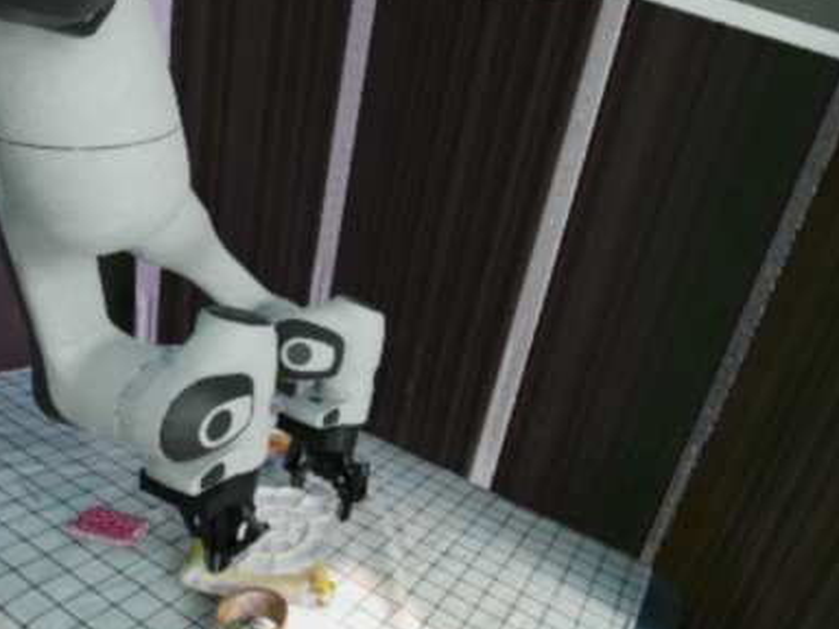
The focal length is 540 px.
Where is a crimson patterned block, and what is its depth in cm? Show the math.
Pixel: (116, 525)
Opposite edges: (76, 516), (139, 533)
Size in the image = sqrt((139 - 76)^2 + (533 - 516)^2) = 65 px
True size ≈ 9.6 cm
Depth = focal length * true size / size in the image = 540 * 9.6 / 65 = 79.8 cm
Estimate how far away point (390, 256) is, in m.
1.283
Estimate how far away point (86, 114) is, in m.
0.301
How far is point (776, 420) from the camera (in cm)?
109.4
